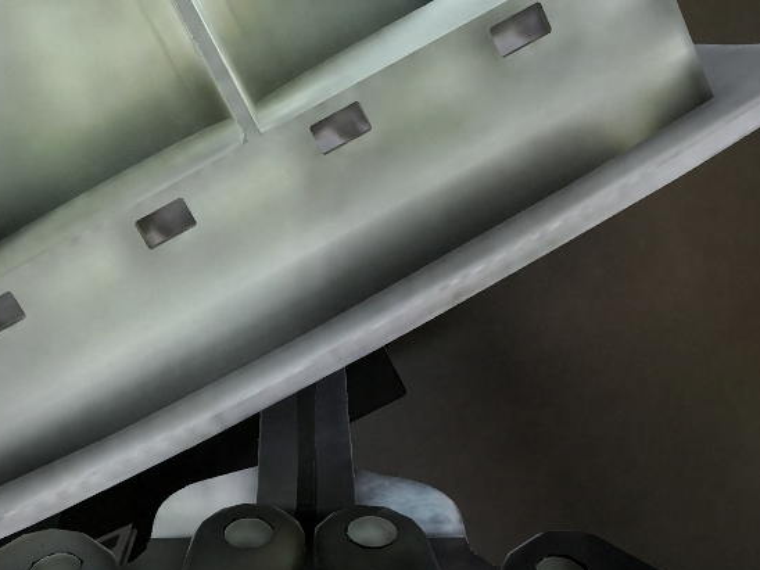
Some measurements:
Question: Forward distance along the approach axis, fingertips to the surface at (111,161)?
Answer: Approximately 40 mm

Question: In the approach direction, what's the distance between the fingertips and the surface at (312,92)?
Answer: Approximately 11 mm

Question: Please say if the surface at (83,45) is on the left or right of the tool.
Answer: Left

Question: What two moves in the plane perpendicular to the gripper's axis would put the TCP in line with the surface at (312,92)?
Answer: 1 mm to the right; 47 mm up

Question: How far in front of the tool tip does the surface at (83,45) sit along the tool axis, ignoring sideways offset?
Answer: Approximately 43 mm

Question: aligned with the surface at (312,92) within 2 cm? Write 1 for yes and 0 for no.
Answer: 0

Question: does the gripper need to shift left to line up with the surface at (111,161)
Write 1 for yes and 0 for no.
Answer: 1

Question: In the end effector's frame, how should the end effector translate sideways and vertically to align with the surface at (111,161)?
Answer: 33 mm to the left; 29 mm up

